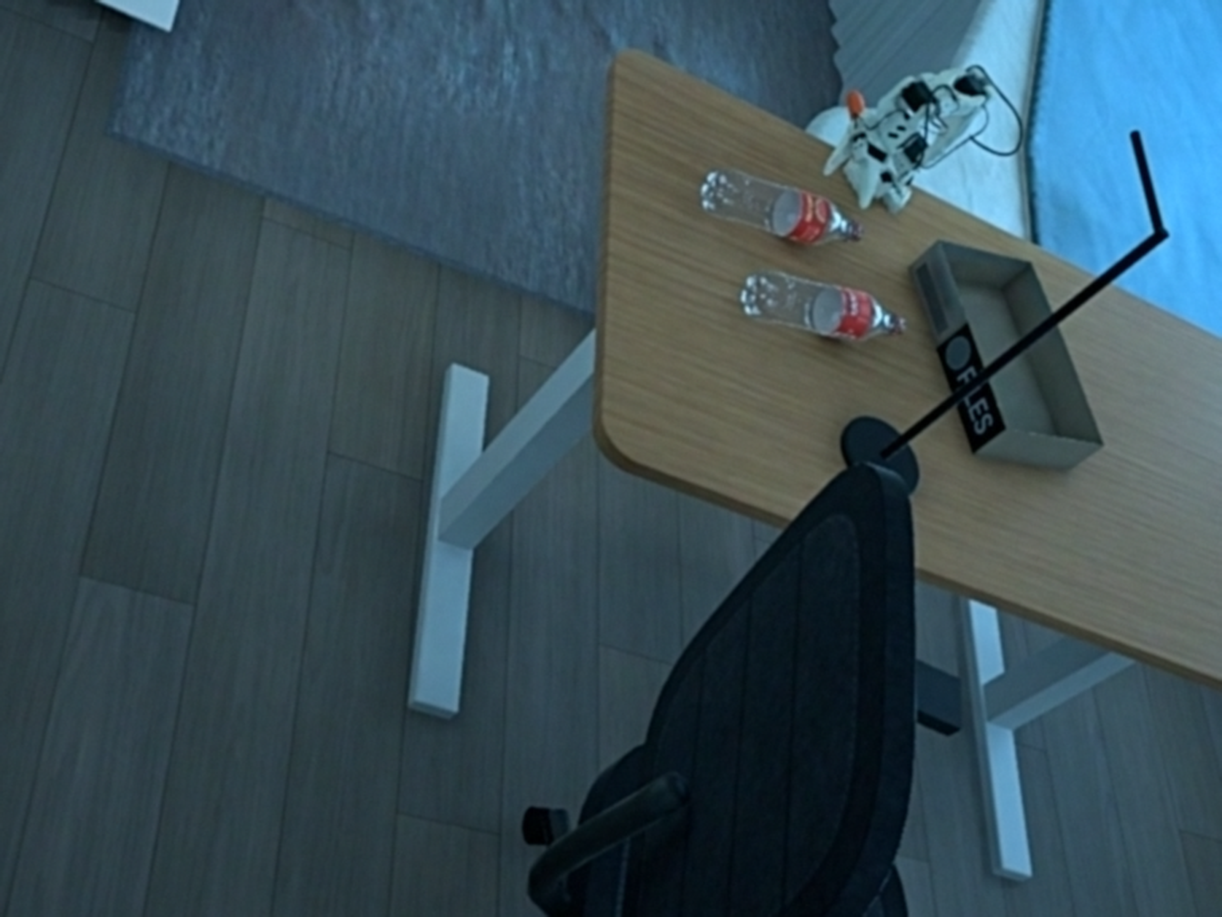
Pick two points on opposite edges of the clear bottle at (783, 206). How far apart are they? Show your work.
Real span ≈ 6.2 cm
Endpoints: (775, 233), (789, 188)
Apparent span = √((789 - 775)² + (233 - 188)²) = 47 px
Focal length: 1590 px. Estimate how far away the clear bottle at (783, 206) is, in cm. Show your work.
Distance from the camera = focal length · real span / apparent span = 1590 · 6.2 / 47 = 209.7 cm
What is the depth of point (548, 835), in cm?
225.3
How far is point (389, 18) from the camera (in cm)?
310.5
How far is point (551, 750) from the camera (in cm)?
243.1
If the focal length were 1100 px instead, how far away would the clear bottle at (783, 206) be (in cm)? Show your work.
Distance from the camera = focal length · real span / apparent span = 1100 · 6.2 / 47 = 145.1 cm
